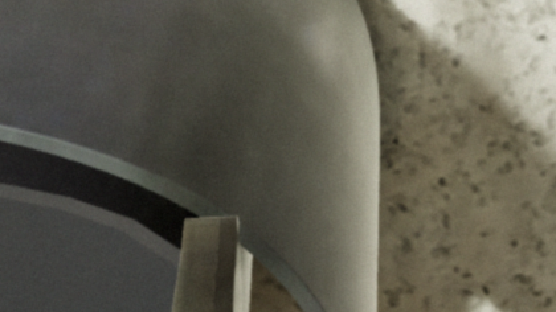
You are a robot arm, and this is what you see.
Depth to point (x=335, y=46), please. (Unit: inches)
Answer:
Roughly 11.7 in.
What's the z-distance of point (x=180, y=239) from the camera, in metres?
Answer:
Its depth is about 0.232 m.
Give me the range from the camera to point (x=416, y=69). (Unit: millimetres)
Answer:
Looks like 352 mm.
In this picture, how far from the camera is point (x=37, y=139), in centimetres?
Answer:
I'd say 20.5 cm.
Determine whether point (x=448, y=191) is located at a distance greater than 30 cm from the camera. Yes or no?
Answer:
yes
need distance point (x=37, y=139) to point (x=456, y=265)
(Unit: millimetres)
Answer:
approx 212 mm
